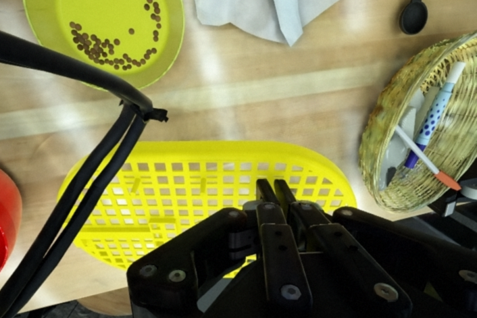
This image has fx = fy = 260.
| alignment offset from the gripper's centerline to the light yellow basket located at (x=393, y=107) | Right 171 mm / up 39 mm. |
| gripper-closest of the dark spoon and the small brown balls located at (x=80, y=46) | The small brown balls. |
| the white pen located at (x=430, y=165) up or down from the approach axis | Down. |
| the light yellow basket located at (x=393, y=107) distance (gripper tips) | 238 mm. |
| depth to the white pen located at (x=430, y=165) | 360 mm. |
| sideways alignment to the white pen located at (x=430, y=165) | Right 258 mm. |
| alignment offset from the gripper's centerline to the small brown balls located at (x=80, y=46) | Left 166 mm / up 99 mm. |
